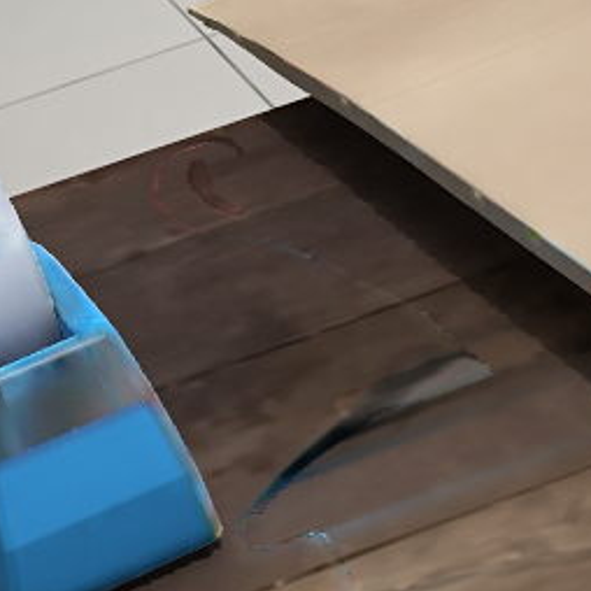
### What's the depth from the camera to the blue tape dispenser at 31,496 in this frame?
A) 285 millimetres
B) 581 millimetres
B

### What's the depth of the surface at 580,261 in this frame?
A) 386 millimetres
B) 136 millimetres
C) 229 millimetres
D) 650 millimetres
D

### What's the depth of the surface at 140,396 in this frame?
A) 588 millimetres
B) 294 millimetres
A

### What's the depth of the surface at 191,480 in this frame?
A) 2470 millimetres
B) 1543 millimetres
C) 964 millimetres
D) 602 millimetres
D

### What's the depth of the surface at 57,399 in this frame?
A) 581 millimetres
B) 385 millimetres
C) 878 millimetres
A

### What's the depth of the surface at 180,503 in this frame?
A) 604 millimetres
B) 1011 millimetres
A

